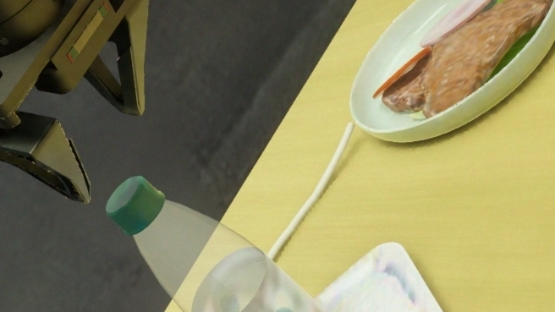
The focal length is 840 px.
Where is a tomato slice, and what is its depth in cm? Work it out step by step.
Position in the image: (380, 92)
Edge pixels: (372, 97), (430, 47)
Apparent span = √((430 - 372)² + (97 - 47)²) = 77 px
True span ≈ 6.7 cm
Depth = focal length · true span / apparent span = 840 · 6.7 / 77 = 73.1 cm
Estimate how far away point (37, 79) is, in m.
0.360
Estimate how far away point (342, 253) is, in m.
0.698
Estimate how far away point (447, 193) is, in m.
0.650
